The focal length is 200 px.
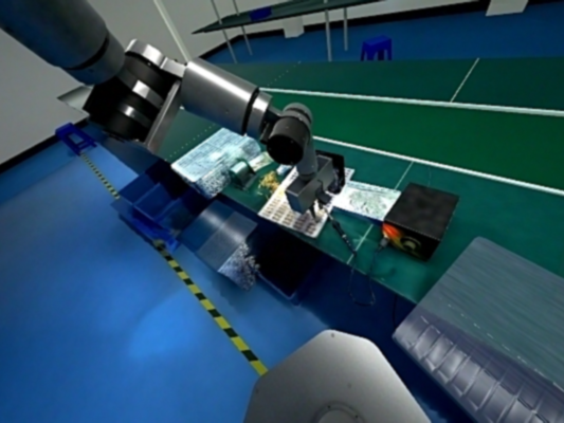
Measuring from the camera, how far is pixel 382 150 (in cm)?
79.6

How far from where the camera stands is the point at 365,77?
3.963 feet

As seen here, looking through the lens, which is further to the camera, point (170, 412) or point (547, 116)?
point (170, 412)

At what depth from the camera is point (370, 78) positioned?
118.2 cm

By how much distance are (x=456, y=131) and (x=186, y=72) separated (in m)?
0.932

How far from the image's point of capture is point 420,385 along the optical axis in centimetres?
90.2

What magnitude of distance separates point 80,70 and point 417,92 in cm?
123.0

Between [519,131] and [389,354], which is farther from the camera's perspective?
[389,354]

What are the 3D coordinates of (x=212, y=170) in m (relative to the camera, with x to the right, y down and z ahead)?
(-0.278, -0.165, 0.842)

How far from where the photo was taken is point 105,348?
1.481 metres

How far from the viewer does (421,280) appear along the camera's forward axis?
0.477m

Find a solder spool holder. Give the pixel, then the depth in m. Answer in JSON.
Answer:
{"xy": [249, 175], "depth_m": 0.918}

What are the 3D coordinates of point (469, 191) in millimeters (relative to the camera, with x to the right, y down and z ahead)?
(566, -59, 579)

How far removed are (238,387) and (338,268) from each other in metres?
0.869

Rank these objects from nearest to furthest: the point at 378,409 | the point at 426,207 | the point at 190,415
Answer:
the point at 426,207 < the point at 378,409 < the point at 190,415

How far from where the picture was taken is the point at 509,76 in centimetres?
84.7

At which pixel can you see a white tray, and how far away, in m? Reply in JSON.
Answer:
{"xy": [388, 198], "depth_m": 0.643}

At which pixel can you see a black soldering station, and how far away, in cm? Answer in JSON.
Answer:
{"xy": [422, 206], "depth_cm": 48.7}

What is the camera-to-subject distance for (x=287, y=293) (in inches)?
52.52

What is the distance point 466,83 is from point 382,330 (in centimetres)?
129.8
